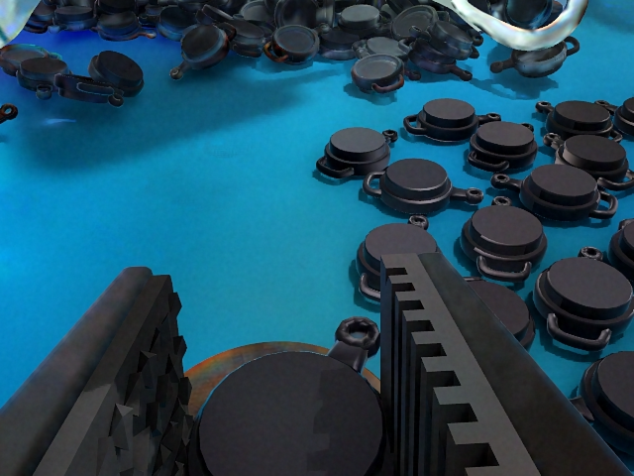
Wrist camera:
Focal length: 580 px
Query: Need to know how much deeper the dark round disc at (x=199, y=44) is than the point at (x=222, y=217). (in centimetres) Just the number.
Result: 9
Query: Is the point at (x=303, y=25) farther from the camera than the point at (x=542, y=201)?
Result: Yep
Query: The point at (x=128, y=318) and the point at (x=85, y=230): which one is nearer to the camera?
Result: point at (x=128, y=318)
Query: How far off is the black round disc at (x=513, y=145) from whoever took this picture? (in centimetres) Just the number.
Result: 21
